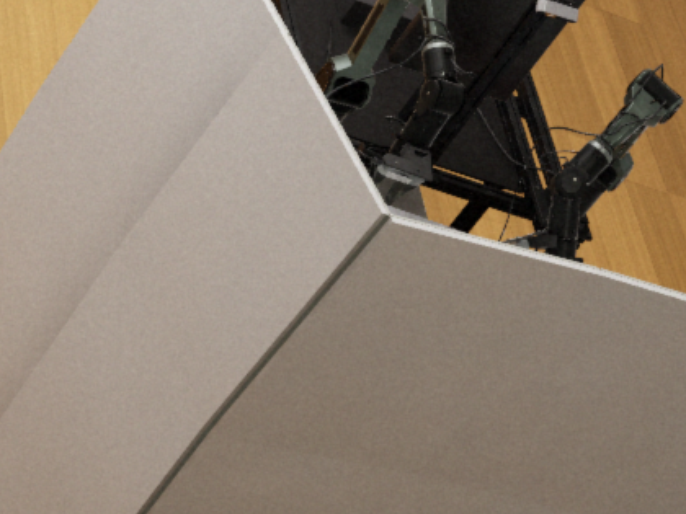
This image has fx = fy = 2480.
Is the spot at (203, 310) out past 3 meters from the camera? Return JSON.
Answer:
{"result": true}
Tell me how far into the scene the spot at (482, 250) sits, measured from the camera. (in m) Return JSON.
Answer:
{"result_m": 3.86}
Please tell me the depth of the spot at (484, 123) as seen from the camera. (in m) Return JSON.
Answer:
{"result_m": 5.14}
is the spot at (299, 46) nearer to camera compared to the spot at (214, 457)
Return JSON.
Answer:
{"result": false}
